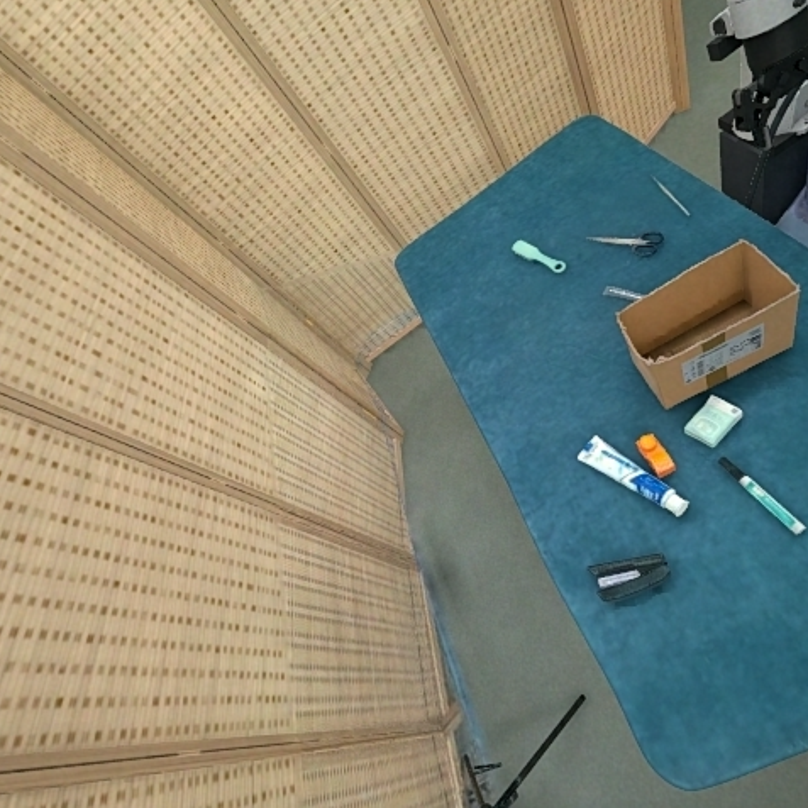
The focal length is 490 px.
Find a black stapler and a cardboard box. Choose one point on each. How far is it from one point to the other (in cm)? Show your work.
Black stapler: pixel (629, 585), depth: about 75.9 cm
Cardboard box: pixel (705, 348), depth: about 76.2 cm
Offset across the image: about 39.0 cm
Depth offset = 76.2 - 75.9 = 0.3 cm
Total distance = sqrt(offset across the image^2 + depth offset^2) = sqrt(39.0^2 + 0.3^2) = 39.0 cm
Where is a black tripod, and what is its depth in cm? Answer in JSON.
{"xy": [502, 800], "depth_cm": 112.4}
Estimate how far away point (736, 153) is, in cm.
110.7
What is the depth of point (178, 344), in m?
1.190
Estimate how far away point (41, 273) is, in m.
0.948
